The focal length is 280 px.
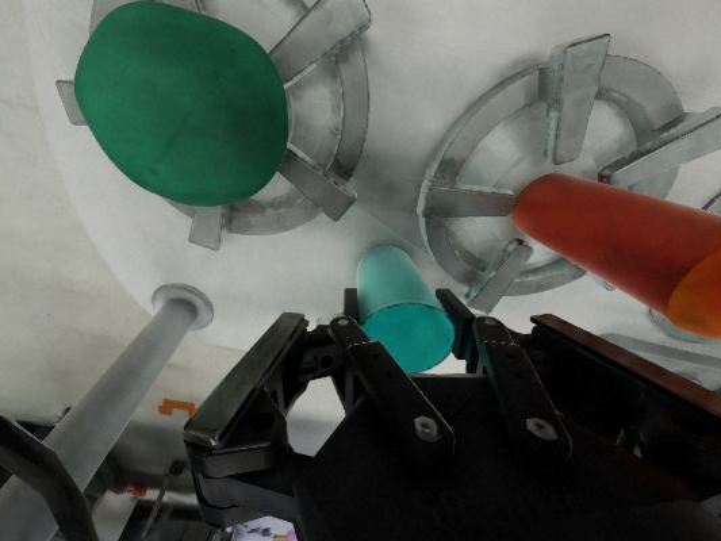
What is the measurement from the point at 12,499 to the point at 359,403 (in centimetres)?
12.9

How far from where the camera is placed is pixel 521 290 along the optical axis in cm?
19.9

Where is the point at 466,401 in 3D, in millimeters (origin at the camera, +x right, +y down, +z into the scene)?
(29, 37, 83)

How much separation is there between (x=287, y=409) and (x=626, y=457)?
0.303 feet

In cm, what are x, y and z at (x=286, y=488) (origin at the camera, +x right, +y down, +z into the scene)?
(-1.7, 4.9, 6.2)

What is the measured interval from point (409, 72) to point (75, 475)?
0.227 metres

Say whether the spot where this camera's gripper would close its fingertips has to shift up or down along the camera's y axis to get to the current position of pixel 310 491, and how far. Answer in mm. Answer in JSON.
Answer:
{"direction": "down", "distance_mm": 26}

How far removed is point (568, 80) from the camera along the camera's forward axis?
0.411ft

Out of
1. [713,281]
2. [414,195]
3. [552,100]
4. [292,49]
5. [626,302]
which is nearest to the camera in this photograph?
[713,281]

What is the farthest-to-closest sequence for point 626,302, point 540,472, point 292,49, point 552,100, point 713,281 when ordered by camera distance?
point 626,302 > point 552,100 > point 292,49 > point 713,281 > point 540,472

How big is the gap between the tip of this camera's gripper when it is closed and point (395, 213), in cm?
5.4

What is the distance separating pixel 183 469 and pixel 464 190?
1.603 meters

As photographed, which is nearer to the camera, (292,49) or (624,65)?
(292,49)

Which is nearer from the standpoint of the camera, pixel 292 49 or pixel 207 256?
pixel 292 49

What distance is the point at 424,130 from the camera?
155mm

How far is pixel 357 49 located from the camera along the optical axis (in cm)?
12.5

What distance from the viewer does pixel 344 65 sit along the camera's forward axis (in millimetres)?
127

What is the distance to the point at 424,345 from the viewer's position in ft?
0.526

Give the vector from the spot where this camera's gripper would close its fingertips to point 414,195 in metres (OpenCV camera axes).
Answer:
(0.013, -0.063, 0.005)

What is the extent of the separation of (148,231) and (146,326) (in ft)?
0.198

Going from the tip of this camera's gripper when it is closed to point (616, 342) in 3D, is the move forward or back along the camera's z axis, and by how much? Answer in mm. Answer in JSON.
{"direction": "forward", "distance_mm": 66}

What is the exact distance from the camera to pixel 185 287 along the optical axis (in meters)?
0.191

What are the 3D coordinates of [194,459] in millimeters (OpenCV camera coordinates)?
(-38, 43, 61)

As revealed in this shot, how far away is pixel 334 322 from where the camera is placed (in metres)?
0.116

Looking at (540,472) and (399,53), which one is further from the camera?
(399,53)

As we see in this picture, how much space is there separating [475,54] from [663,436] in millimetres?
156

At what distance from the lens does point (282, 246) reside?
0.602 feet
